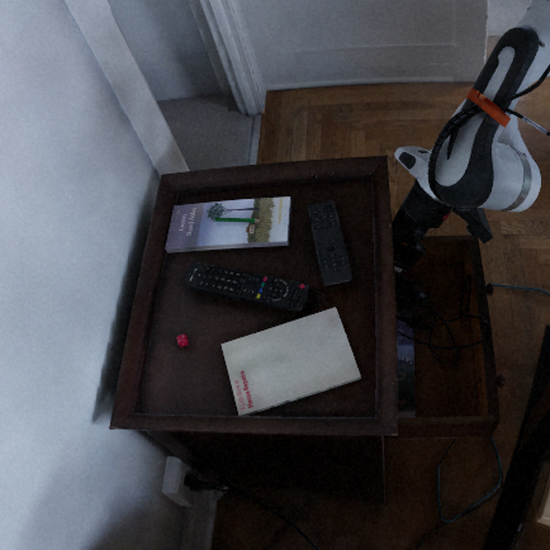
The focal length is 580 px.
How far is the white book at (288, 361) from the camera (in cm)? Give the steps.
Real span ≈ 18.5 cm
Endpoints: (230, 381), (348, 342)
Apparent span = √((348 − 230)² + (381 − 342)²) = 124 px
Distance = focal length × real span / apparent span = 580 × 18.5 / 124 = 86.5 cm
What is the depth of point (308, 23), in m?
1.78
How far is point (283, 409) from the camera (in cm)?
84.1
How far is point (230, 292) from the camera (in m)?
0.92
